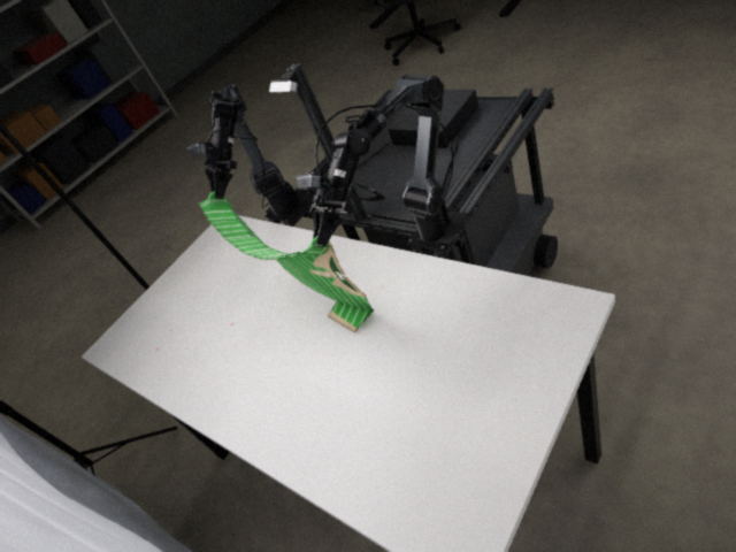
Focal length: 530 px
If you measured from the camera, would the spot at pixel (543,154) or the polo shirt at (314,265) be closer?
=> the polo shirt at (314,265)
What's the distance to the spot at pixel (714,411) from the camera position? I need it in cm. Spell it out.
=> one hundred sixty-seven centimetres
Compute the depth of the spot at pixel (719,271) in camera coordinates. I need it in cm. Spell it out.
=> two hundred centimetres
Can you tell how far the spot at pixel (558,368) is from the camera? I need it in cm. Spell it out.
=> one hundred eleven centimetres
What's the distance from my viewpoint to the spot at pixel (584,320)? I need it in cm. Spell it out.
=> one hundred seventeen centimetres
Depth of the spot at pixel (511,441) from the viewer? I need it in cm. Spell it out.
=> one hundred four centimetres
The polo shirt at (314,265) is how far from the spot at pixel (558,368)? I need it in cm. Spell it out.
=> fifty-nine centimetres
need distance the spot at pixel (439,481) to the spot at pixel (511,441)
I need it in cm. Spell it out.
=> sixteen centimetres
